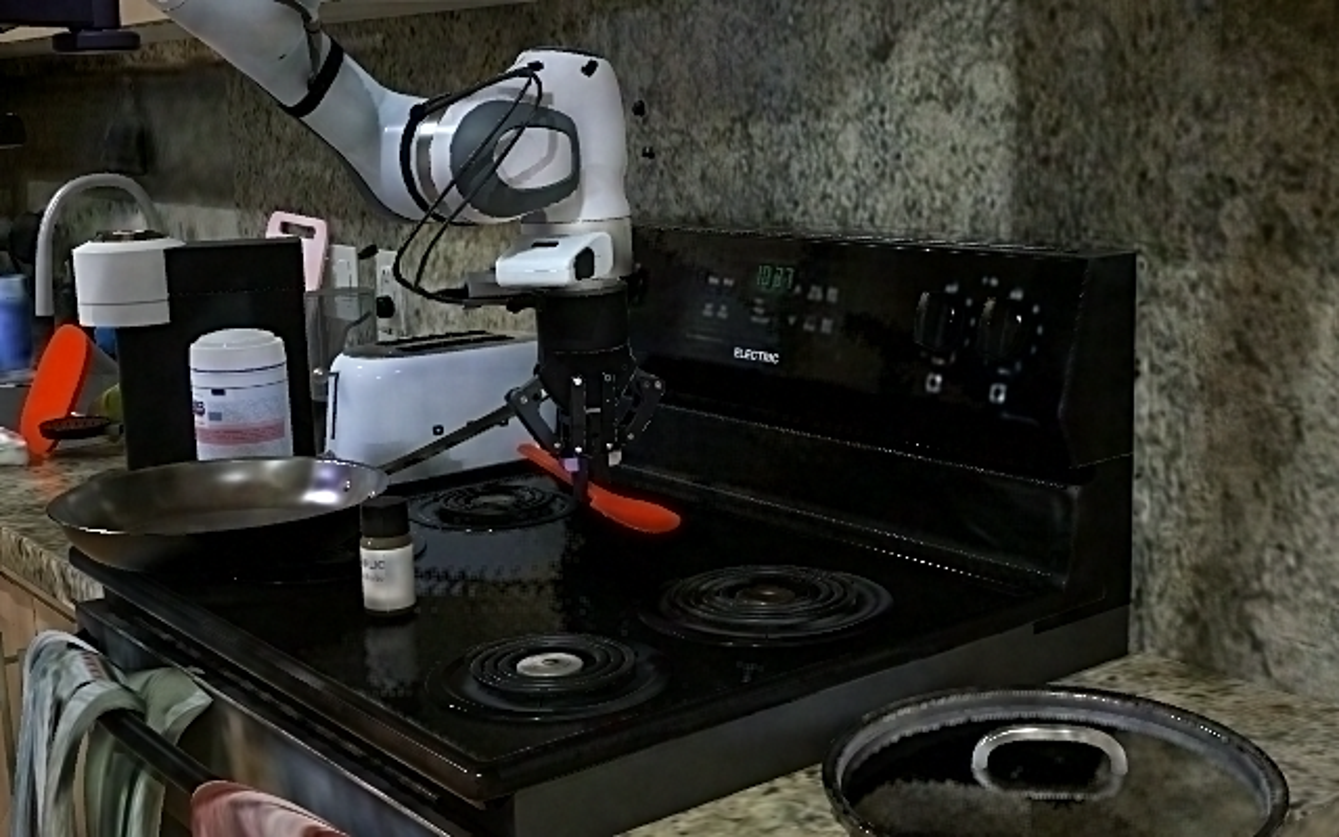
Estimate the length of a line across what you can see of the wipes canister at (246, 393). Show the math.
True size ≈ 10.6 cm
Edge pixels: (192, 397), (288, 390)
Apparent size = √((288 − 192)² + (397 − 390)²) = 96 px
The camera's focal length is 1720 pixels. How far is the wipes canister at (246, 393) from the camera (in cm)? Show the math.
Distance = focal length × true size / apparent size = 1720 × 10.6 / 96 = 189.9 cm
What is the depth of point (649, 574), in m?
1.513
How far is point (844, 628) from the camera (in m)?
1.332
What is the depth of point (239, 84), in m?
2.705
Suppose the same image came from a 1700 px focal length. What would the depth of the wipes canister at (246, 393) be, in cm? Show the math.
Distance = focal length × true size / apparent size = 1700 × 10.6 / 96 = 187.7 cm
